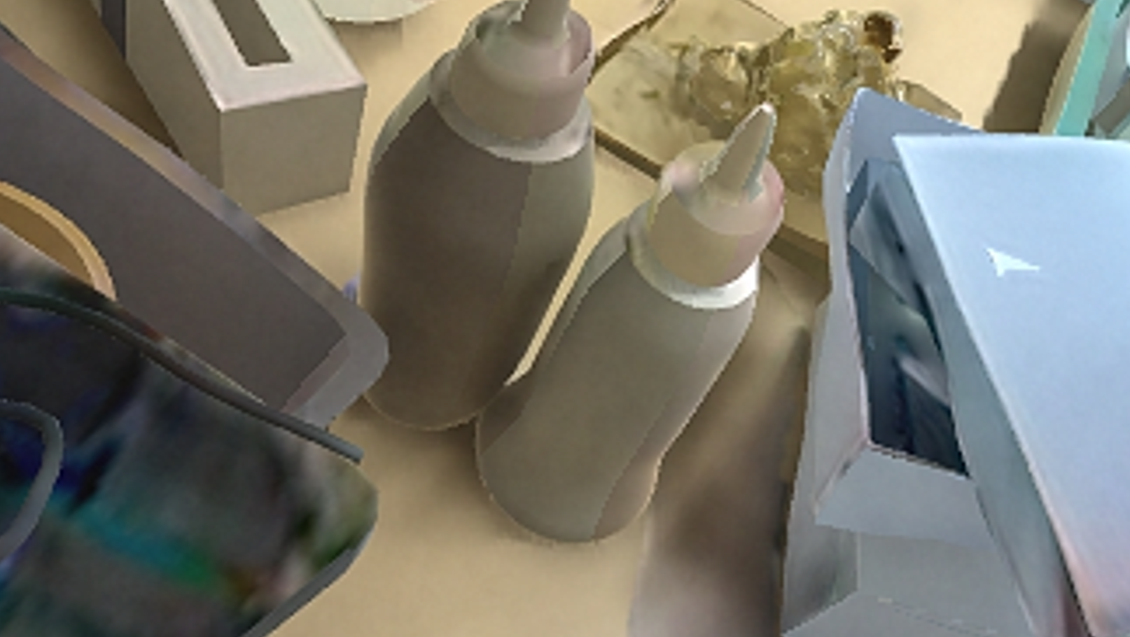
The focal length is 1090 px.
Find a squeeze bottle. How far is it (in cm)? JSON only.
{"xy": [617, 344], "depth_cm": 24.4}
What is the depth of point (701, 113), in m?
0.425
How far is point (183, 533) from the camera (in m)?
0.184
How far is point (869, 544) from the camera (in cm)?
29.0
